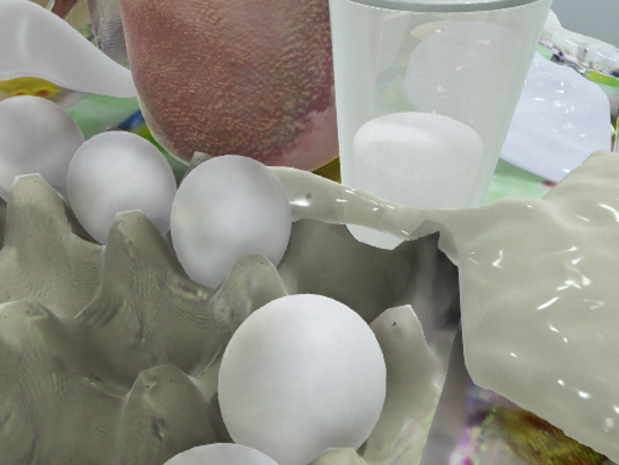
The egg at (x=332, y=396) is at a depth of 114 mm.
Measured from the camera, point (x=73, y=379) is 143 mm away.
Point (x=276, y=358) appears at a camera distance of 116 mm.
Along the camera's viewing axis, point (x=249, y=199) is 172 mm out.
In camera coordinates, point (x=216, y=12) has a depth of 198 mm.
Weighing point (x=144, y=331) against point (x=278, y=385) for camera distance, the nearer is point (x=278, y=385).
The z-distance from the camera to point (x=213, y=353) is 158 mm.
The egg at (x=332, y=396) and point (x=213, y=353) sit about 57 mm from each other.
